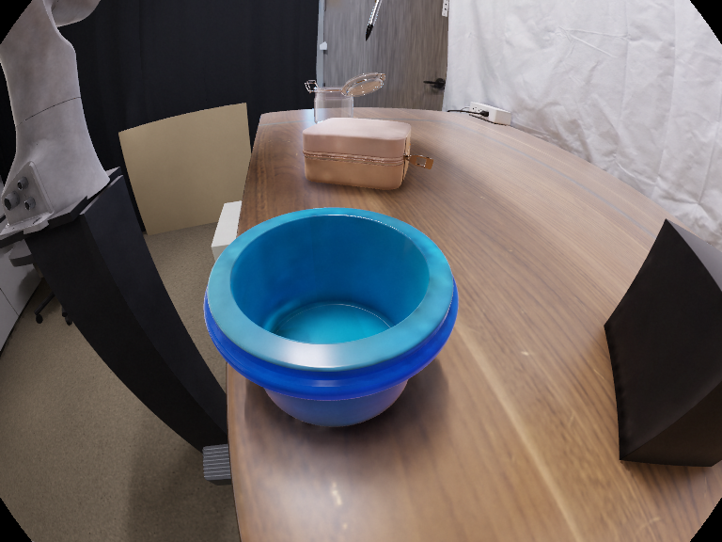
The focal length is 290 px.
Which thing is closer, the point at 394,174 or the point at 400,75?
the point at 394,174

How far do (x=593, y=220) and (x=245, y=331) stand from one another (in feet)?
1.156

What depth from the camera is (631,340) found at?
10.0 cm

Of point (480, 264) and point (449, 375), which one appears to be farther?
point (480, 264)

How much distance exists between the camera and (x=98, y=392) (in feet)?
2.757

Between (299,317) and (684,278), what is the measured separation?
17.7cm

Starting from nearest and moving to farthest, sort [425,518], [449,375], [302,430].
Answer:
[425,518]
[302,430]
[449,375]

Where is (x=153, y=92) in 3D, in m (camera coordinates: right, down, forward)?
(-1.324, -1.138, 1.299)

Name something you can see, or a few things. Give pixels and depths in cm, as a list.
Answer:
- pink square box (360, 142): 23.9 cm
- clear container (332, 99): 48.1 cm
- white power strip box (506, 118): 73.7 cm
- blue bowl (316, 346): 6.4 cm

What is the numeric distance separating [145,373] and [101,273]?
24.3cm

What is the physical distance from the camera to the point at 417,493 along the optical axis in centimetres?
7.7

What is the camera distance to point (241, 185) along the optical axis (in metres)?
1.869

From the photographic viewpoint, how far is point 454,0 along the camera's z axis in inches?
28.71

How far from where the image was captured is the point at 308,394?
0.061 metres

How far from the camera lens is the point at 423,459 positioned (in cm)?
8.7

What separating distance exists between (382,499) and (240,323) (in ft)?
0.238

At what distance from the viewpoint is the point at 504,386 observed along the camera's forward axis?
110 mm

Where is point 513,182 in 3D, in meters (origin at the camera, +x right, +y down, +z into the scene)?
(0.188, -0.109, 0.317)
